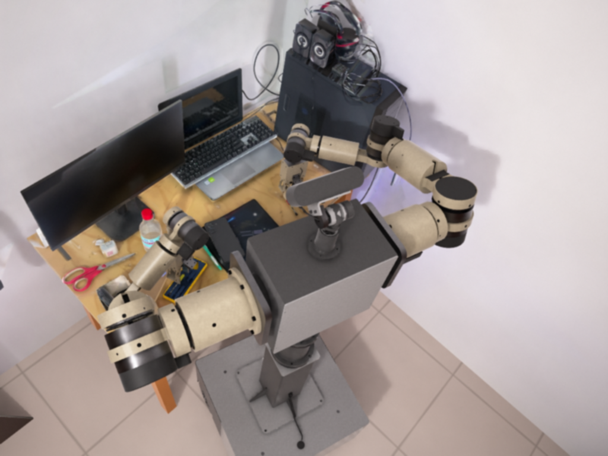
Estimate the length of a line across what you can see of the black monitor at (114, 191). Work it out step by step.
Physical span ≈ 51.2 cm
Opposite edges: (42, 233), (184, 151)
Span in the image = √((184 − 42)² + (233 − 151)²) = 164 px
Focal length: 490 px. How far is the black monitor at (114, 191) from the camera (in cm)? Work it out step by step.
Depth = focal length × physical span ÷ span in the image = 490 × 51.2 ÷ 164 = 153.0 cm
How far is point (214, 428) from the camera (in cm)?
203.3
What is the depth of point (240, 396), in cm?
182.7
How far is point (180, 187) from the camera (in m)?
1.79
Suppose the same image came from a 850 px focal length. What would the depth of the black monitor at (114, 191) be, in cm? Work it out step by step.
Depth = focal length × physical span ÷ span in the image = 850 × 51.2 ÷ 164 = 265.4 cm
